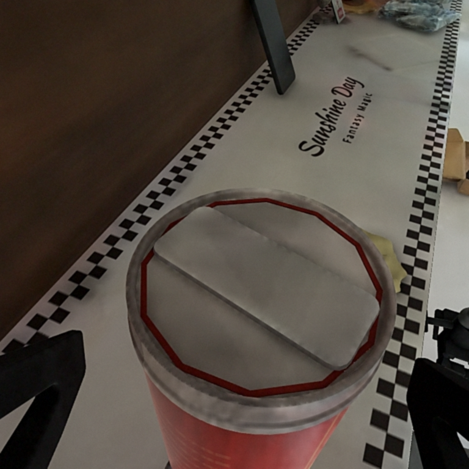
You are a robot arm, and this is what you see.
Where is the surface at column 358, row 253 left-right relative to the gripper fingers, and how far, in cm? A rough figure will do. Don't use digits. right by three centimetres
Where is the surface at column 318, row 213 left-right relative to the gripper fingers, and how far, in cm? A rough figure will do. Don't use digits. right by two centimetres
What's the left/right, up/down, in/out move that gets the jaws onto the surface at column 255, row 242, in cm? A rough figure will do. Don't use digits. right by zero centimetres; up by three centimetres; forward by one centimetre
